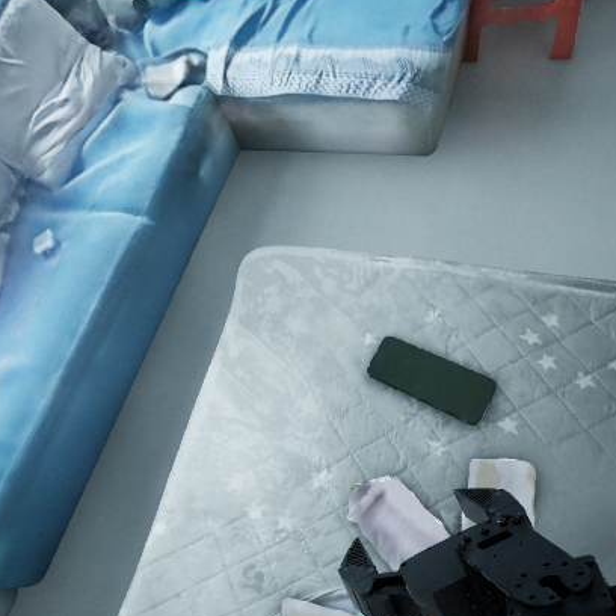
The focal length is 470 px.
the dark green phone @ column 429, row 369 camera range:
64.0 cm
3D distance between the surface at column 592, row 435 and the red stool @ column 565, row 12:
151.2 cm
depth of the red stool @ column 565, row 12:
154.8 cm
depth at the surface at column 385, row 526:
54.6 cm
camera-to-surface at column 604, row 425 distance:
57.4 cm
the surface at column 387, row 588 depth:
34.5 cm
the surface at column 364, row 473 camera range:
60.8 cm
